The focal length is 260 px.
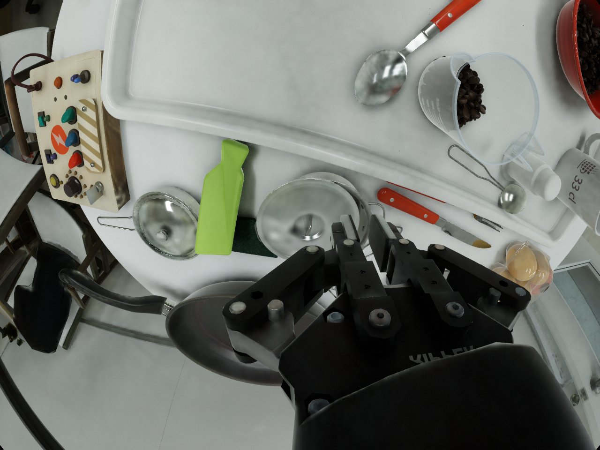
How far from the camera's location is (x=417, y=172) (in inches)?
9.32

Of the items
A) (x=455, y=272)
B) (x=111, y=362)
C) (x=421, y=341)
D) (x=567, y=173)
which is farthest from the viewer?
(x=111, y=362)

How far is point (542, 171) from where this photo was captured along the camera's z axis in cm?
17.1

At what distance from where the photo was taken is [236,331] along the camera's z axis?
3.22 inches

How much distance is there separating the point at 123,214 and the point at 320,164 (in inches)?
10.95

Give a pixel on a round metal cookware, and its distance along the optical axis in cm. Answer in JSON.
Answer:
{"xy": [164, 236], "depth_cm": 26.2}

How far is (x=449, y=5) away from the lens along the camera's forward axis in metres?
0.138

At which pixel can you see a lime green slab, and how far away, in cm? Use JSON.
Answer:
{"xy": [213, 203], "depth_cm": 24.8}

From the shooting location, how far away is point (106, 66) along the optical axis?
0.163 m

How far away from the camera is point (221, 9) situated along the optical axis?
0.163 m

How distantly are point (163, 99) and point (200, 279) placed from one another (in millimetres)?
259

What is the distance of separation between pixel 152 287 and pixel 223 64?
0.371 metres

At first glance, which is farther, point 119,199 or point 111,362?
point 111,362

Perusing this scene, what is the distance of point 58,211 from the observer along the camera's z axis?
72.1 centimetres

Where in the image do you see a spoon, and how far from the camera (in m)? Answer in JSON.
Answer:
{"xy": [383, 85], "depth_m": 0.194}

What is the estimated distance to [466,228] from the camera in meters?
0.288

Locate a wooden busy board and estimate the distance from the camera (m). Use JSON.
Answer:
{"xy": [71, 133], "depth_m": 0.197}

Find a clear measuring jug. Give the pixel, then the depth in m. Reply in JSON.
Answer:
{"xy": [512, 118], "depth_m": 0.149}

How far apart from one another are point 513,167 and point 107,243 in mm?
574

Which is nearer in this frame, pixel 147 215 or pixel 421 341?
pixel 421 341

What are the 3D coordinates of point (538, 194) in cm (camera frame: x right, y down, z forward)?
(24.6, -3.1, 18.2)

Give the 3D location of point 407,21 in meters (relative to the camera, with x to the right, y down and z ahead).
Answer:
(0.094, -0.179, 0.161)
